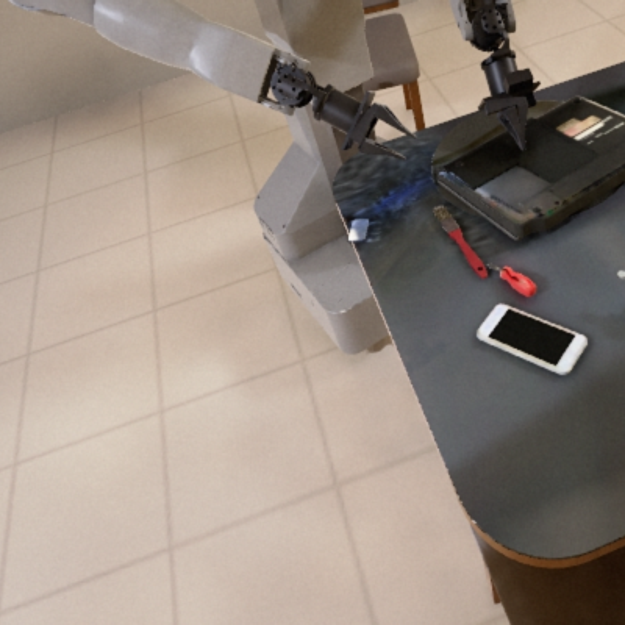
> Where along the depth axis is the black laptop near [521, 191], counting from the camera?
roughly 1078 millimeters
> I'm curious how long the white smartphone is.
roughly 146 millimeters
